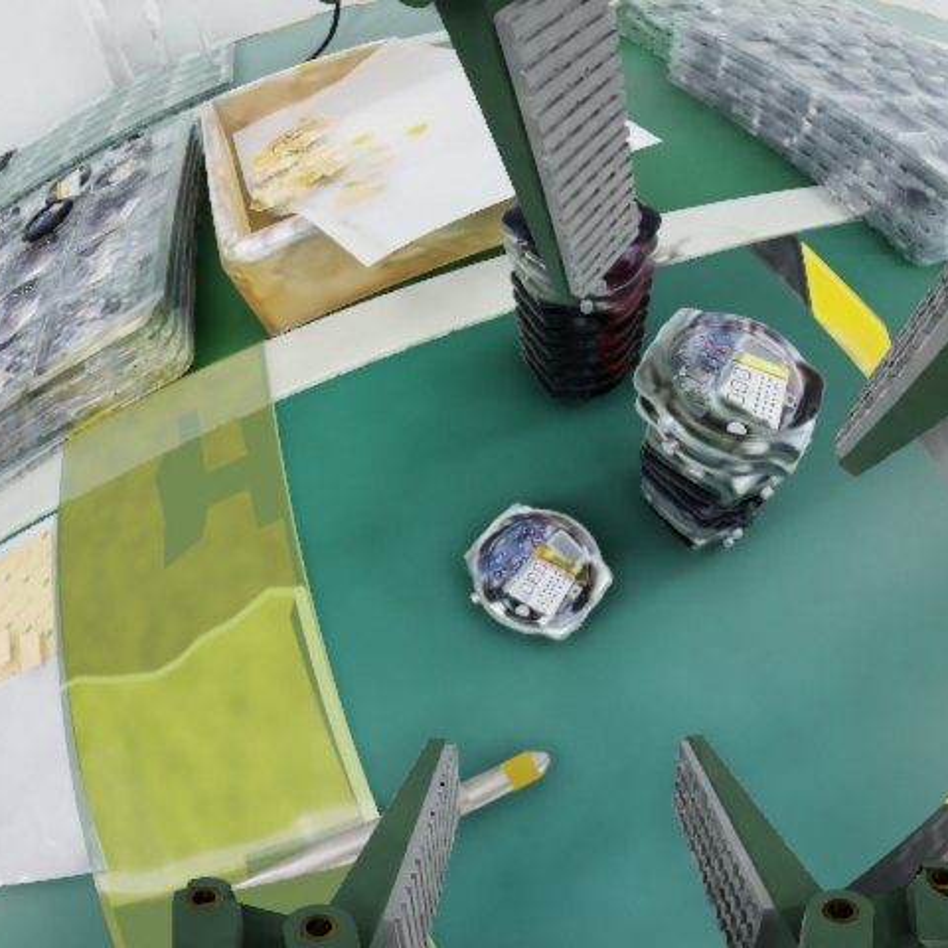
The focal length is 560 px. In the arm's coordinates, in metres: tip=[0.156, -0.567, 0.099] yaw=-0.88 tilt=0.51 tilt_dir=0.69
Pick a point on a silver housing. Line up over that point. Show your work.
Silver housing: pixel (542, 593)
Where the gripper would land: (562, 772)
Offset right in the picture ≈ -0.006 m
Offset up in the picture ≈ 0.060 m
Picture right, in the arm's axes = (cos(yaw), sin(yaw)) = (cos(-0.88), sin(-0.88)) = (0.637, -0.771)
Picture up, in the arm's axes = (-sin(yaw), cos(yaw)) = (0.771, 0.637)
Move = offset right · picture right + offset up · picture up = -0.006 · (0.637, -0.771) + 0.060 · (0.771, 0.637) = (0.042, 0.043) m
Target = tip + move = (0.156, -0.567) + (0.042, 0.043) = (0.198, -0.524) m
Length of the move = √(0.042² + 0.043²) = 0.060 m
Lined up to begin with (within 0.02 m)? 0.060 ≥ 0.02, so no
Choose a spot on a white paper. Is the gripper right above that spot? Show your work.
White paper: pixel (417, 78)
Where the gripper would land: (562, 772)
Offset right in the picture ≈ -0.090 m
Offset up in the picture ≈ 0.386 m
Picture right, in the arm's axes = (cos(yaw), sin(yaw)) = (cos(-0.88), sin(-0.88)) = (0.637, -0.771)
Picture up, in the arm's axes = (-sin(yaw), cos(yaw)) = (0.771, 0.637)
Move = offset right · picture right + offset up · picture up = -0.090 · (0.637, -0.771) + 0.386 · (0.771, 0.637) = (0.240, 0.315) m
Target = tip + move = (0.156, -0.567) + (0.240, 0.315) = (0.396, -0.252) m
Length of the move = √(0.240² + 0.315²) = 0.396 m
Lined up (within 0.02 m)? 0.396 ≥ 0.02, so no
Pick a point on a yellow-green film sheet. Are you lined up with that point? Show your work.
Yellow-green film sheet: pixel (178, 755)
Where the gripper would land: (562, 772)
Offset right in the picture ≈ -0.141 m
Offset up in the picture ≈ -0.008 m (measured in the arm's xy plane; from this camera angle, the point appears above the landing spot)
Picture right, in the arm's axes = (cos(yaw), sin(yaw)) = (cos(-0.88), sin(-0.88)) = (0.637, -0.771)
Picture up, in the arm's axes = (-sin(yaw), cos(yaw)) = (0.771, 0.637)
Move = offset right · picture right + offset up · picture up = -0.141 · (0.637, -0.771) + (-0.008) · (0.771, 0.637) = (-0.096, 0.104) m
Target = tip + move = (0.156, -0.567) + (-0.096, 0.104) = (0.060, -0.463) m
Length of the move = √((-0.096)² + 0.104²) = 0.142 m
Lined up (within 0.02 m)? 0.142 ≥ 0.02, so no
